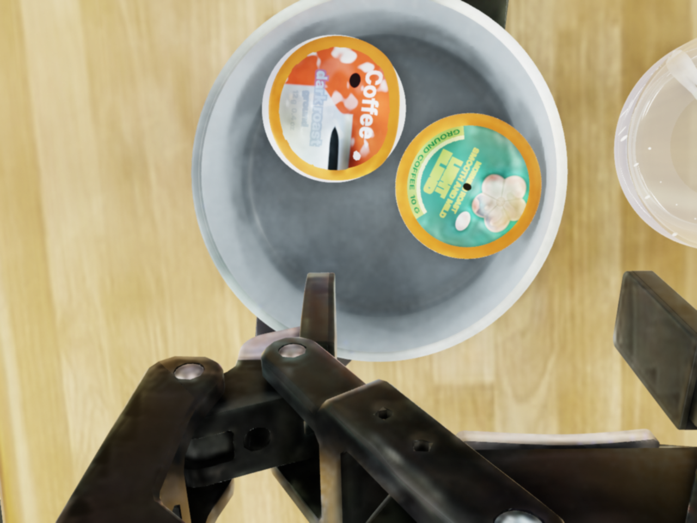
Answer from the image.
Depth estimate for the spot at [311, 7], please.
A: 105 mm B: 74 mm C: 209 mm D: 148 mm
C
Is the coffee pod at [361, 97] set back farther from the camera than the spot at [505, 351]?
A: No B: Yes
A
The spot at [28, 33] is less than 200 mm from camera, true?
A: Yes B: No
B
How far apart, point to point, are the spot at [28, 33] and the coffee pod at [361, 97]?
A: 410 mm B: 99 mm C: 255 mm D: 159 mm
D
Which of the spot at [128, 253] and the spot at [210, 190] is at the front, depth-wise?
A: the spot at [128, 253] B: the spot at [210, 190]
B
